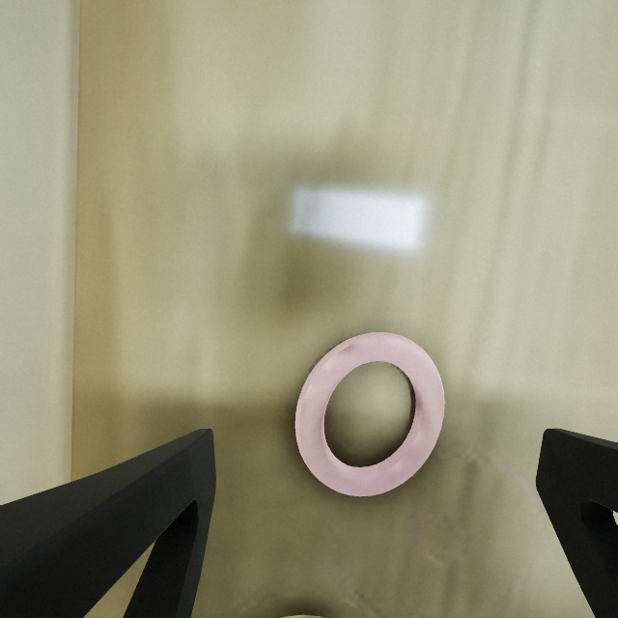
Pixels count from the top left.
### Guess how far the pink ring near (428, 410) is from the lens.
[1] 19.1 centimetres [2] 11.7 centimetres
[2] 11.7 centimetres

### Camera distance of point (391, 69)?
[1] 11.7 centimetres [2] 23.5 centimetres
[1] 11.7 centimetres

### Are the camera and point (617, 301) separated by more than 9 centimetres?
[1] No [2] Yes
[2] Yes

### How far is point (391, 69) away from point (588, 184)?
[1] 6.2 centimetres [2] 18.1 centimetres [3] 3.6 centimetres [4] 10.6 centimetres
[1] 6.2 centimetres

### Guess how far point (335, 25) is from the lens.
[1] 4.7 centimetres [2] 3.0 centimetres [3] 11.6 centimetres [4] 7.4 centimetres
[3] 11.6 centimetres

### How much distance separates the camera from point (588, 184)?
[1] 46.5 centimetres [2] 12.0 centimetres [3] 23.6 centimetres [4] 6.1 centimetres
[2] 12.0 centimetres

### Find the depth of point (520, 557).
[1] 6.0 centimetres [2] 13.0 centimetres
[2] 13.0 centimetres

